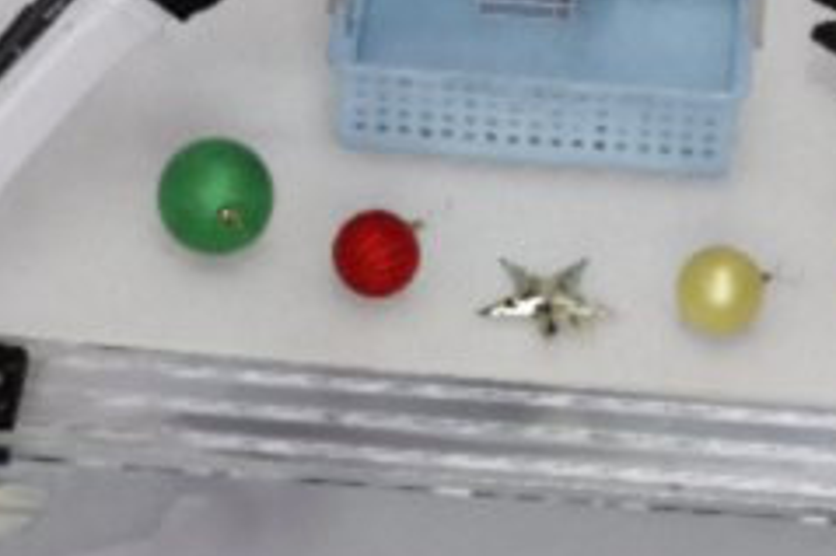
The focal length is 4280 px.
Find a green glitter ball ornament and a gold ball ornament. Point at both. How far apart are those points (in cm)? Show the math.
Green glitter ball ornament: at (215, 173), depth ≈ 281.8 cm
Gold ball ornament: at (704, 281), depth ≈ 278.7 cm
Difference in the image plane ≈ 32.8 cm
Depth difference = 281.8 − 278.7 = 3.1 cm
Total distance = √(difference in the image plane² + depth difference²) = √(32.8² + 3.1²) = 32.9 cm
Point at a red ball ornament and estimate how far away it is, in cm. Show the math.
Position in the image: (369, 239)
Opposite edges: (332, 247), (418, 260)
Size in the image = √((418 − 332)² + (260 − 247)²) = 87 px
True size ≈ 5.7 cm
Distance from the camera = focal length × true size / size in the image = 4280 × 5.7 / 87 = 280.4 cm
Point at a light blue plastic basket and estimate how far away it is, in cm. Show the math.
Position in the image: (435, 43)
Opposite edges: (325, 8), (762, 43)
Size in the image = √((762 − 325)² + (43 − 8)²) = 438 px
True size ≈ 29.9 cm
Distance from the camera = focal length × true size / size in the image = 4280 × 29.9 / 438 = 292.2 cm
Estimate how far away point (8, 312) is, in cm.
281.9
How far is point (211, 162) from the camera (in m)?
2.82
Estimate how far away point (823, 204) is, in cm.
292.0
